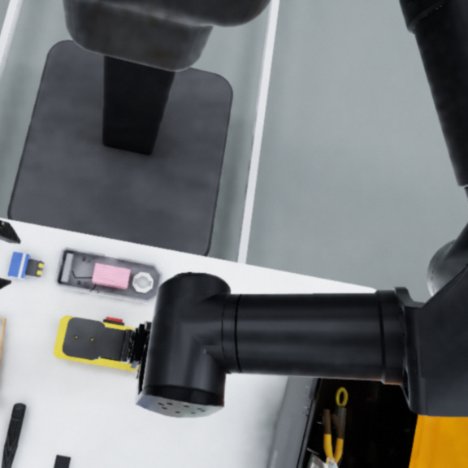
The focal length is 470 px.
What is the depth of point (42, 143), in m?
1.344
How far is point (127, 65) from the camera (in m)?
0.943
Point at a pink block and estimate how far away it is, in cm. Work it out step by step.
Pixel: (117, 277)
Endpoints: (93, 273), (128, 279)
Apparent size = sqrt((128 - 93)**2 + (279 - 273)**2) = 36 px
Physical size ~ 6.3 cm
Depth = focal length * physical size / apparent size = 470 * 6.3 / 36 = 82.2 cm
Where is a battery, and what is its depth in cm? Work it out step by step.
Pixel: (28, 265)
Endpoints: (10, 263), (43, 271)
Apparent size = sqrt((43 - 10)**2 + (271 - 263)**2) = 34 px
Physical size ~ 5.7 cm
Depth = focal length * physical size / apparent size = 470 * 5.7 / 34 = 78.8 cm
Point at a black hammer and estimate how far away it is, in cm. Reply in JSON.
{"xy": [18, 418], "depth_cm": 79.5}
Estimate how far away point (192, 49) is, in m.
0.566
